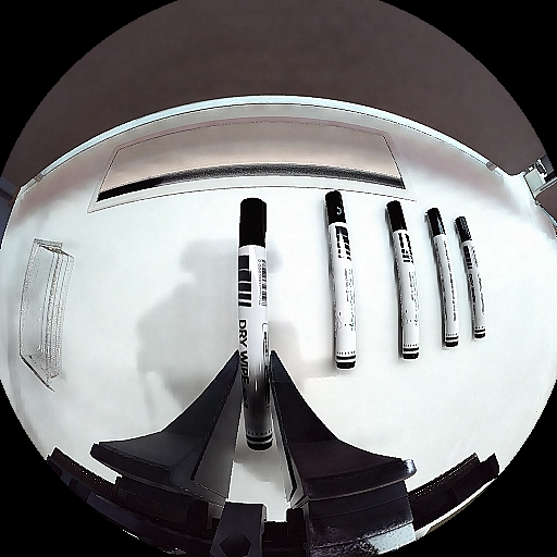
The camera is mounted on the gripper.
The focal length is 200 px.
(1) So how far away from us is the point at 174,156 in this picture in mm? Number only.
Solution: 181
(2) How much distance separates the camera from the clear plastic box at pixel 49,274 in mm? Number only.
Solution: 147
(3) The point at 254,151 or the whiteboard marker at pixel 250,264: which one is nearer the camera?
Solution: whiteboard marker at pixel 250,264
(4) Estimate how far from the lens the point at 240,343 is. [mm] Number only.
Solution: 96
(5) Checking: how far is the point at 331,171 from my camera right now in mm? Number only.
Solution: 182
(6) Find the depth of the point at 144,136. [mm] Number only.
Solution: 190
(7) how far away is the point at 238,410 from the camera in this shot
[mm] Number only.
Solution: 80
